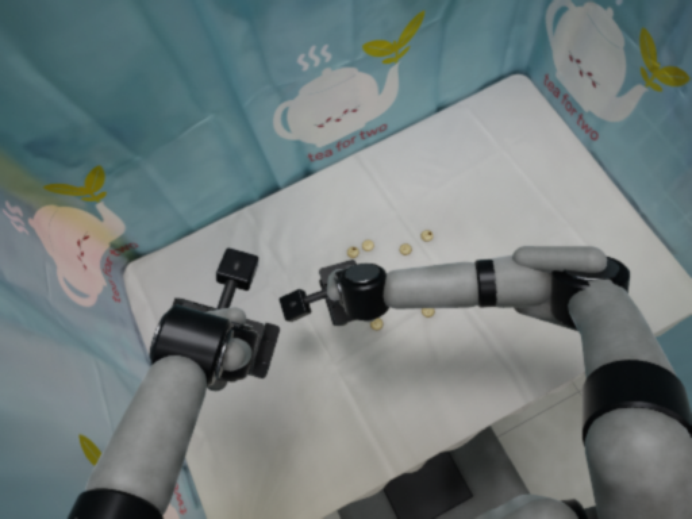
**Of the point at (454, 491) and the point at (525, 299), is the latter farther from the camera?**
no

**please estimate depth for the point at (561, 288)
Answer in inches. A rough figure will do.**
26 inches

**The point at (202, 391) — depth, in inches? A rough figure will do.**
19 inches

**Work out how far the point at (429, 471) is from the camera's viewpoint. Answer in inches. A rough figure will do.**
57 inches

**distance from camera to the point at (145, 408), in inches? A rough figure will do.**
17 inches

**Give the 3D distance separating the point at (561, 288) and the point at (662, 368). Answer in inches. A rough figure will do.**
7 inches

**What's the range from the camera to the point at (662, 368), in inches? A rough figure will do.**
19 inches

